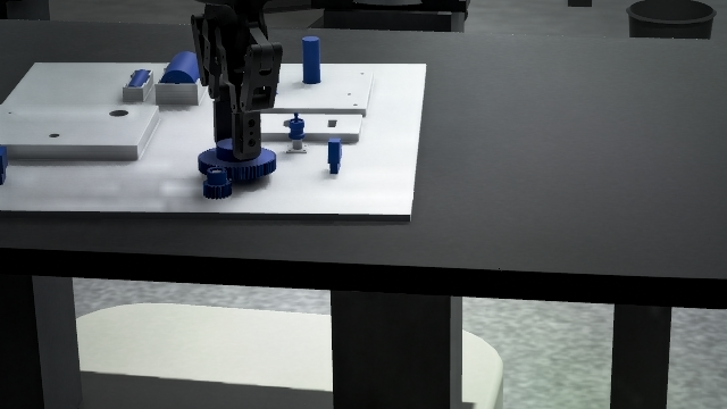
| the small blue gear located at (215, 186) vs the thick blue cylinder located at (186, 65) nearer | The small blue gear |
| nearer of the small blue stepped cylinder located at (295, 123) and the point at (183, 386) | The small blue stepped cylinder located at (295, 123) |
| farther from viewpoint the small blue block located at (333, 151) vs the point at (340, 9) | The point at (340, 9) |
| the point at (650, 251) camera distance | 1.3 metres |
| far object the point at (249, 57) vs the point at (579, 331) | The point at (579, 331) |
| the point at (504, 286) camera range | 1.3 metres |
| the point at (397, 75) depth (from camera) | 1.7 metres |
